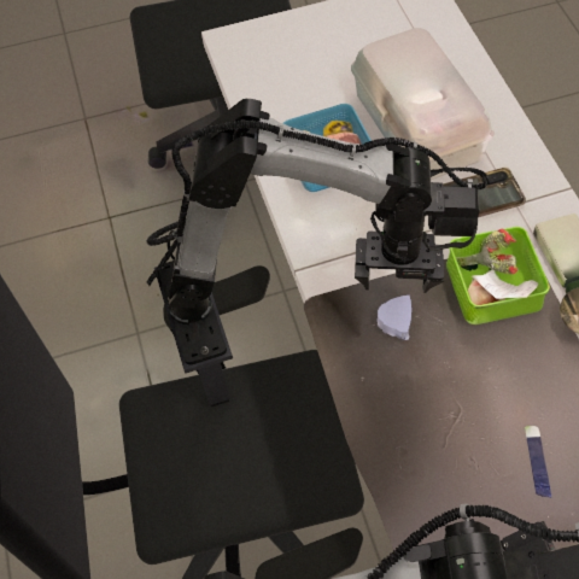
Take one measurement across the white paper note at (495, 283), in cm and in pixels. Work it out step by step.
Actual size ≈ 9.6 cm
Edge pixels: (471, 276), (529, 293)
Apparent size = √((529 − 471)² + (293 − 276)²) = 60 px
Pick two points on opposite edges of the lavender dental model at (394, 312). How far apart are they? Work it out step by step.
Actual size ≈ 6.4 cm
Edge pixels: (394, 298), (394, 336)
Apparent size = 336 − 298 = 38 px
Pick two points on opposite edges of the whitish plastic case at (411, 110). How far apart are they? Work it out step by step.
Actual size ≈ 18.2 cm
Edge pixels: (381, 133), (460, 75)
Apparent size = √((460 − 381)² + (133 − 75)²) = 98 px
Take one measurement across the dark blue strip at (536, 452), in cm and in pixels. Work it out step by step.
Actual size ≈ 11.1 cm
Edge pixels: (532, 425), (543, 496)
Apparent size = √((543 − 532)² + (496 − 425)²) = 72 px
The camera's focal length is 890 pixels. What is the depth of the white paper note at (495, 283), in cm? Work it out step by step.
Distance from the camera = focal length × actual size ÷ apparent size = 890 × 9.6 ÷ 60 = 142.4 cm
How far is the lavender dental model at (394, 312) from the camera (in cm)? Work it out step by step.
Distance from the camera = focal length × actual size ÷ apparent size = 890 × 6.4 ÷ 38 = 149.9 cm
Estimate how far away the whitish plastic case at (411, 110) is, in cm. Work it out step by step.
Distance from the camera = focal length × actual size ÷ apparent size = 890 × 18.2 ÷ 98 = 165.3 cm
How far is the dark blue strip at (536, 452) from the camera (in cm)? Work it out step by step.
Distance from the camera = focal length × actual size ÷ apparent size = 890 × 11.1 ÷ 72 = 137.2 cm
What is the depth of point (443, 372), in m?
1.418
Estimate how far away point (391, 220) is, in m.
1.218
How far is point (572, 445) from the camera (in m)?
1.349
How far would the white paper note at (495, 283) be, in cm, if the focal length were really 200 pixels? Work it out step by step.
Distance from the camera = focal length × actual size ÷ apparent size = 200 × 9.6 ÷ 60 = 32.0 cm
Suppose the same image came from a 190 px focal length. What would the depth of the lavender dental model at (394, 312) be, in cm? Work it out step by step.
Distance from the camera = focal length × actual size ÷ apparent size = 190 × 6.4 ÷ 38 = 32.0 cm
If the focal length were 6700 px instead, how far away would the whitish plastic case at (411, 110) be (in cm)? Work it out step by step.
Distance from the camera = focal length × actual size ÷ apparent size = 6700 × 18.2 ÷ 98 = 1244.3 cm
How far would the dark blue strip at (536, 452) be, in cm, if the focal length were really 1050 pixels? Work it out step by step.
Distance from the camera = focal length × actual size ÷ apparent size = 1050 × 11.1 ÷ 72 = 161.9 cm
